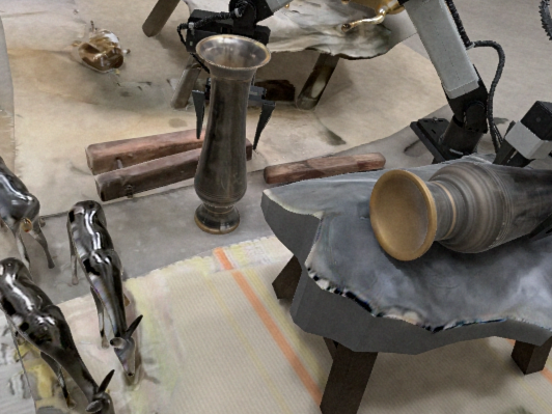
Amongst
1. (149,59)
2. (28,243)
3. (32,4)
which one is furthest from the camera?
(32,4)

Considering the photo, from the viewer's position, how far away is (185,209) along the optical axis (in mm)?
890

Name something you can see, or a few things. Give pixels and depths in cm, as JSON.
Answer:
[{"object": "tall dark vase", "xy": [481, 197], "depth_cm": 45.1}, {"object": "black metal deer figurine", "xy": [23, 305], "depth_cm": 53.3}, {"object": "dark metal vase", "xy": [226, 79], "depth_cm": 64.8}]

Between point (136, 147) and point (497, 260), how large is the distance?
0.674 meters

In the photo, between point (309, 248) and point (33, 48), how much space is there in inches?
43.16

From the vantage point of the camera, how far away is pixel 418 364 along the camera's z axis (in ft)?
2.389

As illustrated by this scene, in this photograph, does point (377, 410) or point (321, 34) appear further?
point (321, 34)

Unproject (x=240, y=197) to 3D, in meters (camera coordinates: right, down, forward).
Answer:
(-0.063, -0.017, 0.809)

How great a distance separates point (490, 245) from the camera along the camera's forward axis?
0.469m

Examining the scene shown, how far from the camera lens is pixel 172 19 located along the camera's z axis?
1.491 meters

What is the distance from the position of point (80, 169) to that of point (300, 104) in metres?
0.565

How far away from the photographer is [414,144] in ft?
3.841

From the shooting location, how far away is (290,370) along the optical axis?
0.686 meters

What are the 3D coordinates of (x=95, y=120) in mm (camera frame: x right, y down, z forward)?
(-410, -196, 1036)

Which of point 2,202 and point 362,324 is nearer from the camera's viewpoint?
point 362,324

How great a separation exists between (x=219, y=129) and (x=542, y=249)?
0.451 metres

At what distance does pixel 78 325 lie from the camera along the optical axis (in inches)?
26.83

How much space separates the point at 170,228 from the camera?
848 millimetres
